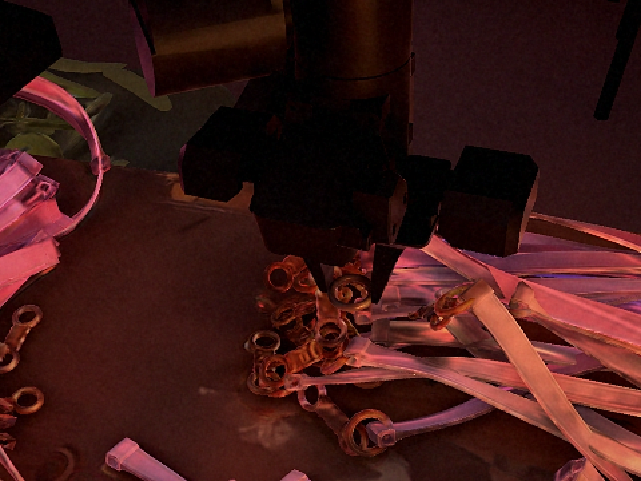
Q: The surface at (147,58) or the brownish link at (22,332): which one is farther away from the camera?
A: The farther one is the brownish link at (22,332).
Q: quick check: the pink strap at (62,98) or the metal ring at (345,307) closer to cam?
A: The metal ring is nearer.
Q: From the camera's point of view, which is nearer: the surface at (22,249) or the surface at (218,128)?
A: The surface at (218,128) is closer.
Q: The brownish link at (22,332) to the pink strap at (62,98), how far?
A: Around 0.193 m.
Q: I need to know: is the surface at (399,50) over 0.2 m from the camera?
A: Yes.
